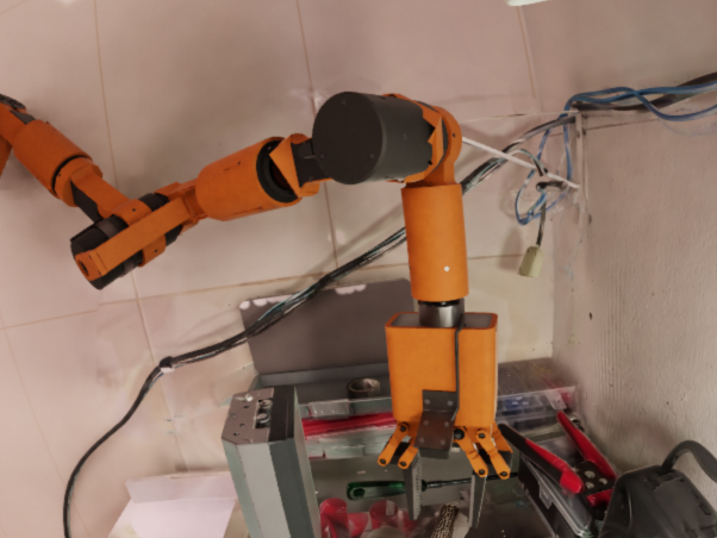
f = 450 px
camera proximity the organizer box @ (521, 383) vs the brown folding knife @ (447, 529):
the brown folding knife
the black portable speaker @ (675, 532) z-depth:
0.207 meters
lens-to-red wire stripper @ (591, 507) distance:
0.317 meters
